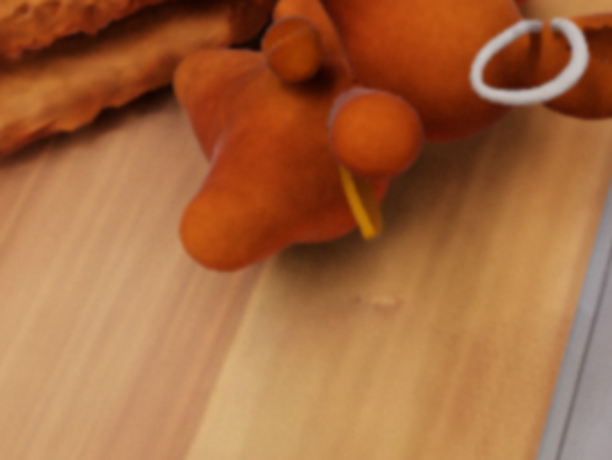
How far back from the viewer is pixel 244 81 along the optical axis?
12.2 centimetres

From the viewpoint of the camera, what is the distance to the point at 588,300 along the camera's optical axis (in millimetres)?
124

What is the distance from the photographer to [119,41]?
13.6cm

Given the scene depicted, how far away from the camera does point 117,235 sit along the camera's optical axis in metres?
0.140

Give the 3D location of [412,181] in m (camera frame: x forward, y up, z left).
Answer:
(0.138, 0.009, -0.019)

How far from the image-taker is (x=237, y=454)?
0.129m

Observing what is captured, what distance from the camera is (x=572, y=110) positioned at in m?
0.103

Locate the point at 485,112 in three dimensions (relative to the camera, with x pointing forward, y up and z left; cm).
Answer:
(10.9, 1.7, -2.5)

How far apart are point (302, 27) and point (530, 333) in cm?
6.2

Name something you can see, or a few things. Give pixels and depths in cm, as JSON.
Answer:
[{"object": "orange plush toy", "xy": [284, 112], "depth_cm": 11.2}]

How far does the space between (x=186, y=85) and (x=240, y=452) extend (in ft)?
0.205

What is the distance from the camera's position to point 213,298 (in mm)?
135

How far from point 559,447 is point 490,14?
0.061 m

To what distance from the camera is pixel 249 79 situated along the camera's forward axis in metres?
0.121

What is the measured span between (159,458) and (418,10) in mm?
83
